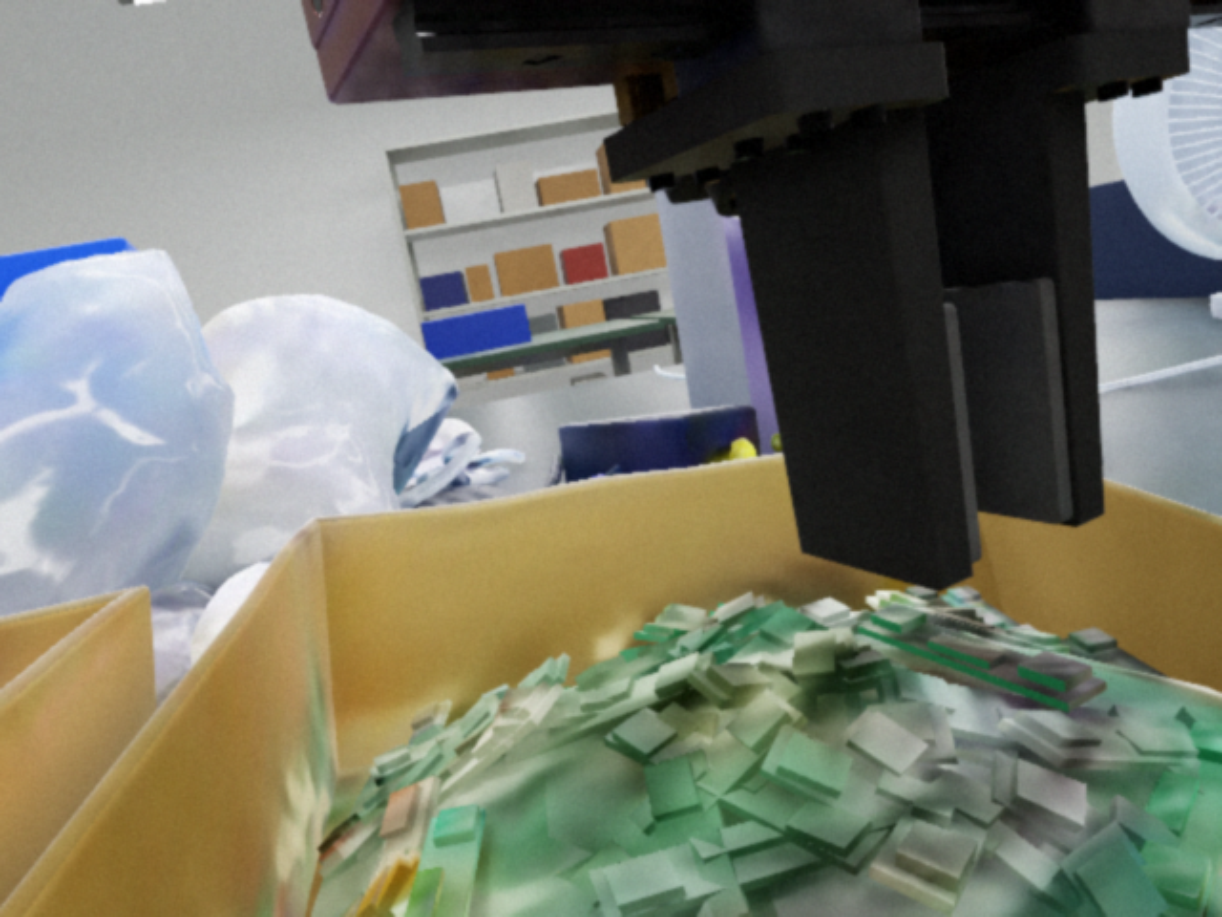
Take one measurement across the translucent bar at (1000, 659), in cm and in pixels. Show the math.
Real size ~ 3.8 cm
Opposite edges: (874, 612), (1095, 695)
Apparent size = sqrt((1095 - 874)**2 + (695 - 612)**2) = 236 px
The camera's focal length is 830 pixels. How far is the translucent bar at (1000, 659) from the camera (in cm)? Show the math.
Distance = focal length * real size / apparent size = 830 * 3.8 / 236 = 13.4 cm
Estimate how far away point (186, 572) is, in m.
0.41
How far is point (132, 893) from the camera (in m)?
0.11
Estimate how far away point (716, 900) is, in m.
0.10
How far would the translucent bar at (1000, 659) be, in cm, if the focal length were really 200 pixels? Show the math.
Distance = focal length * real size / apparent size = 200 * 3.8 / 236 = 3.2 cm
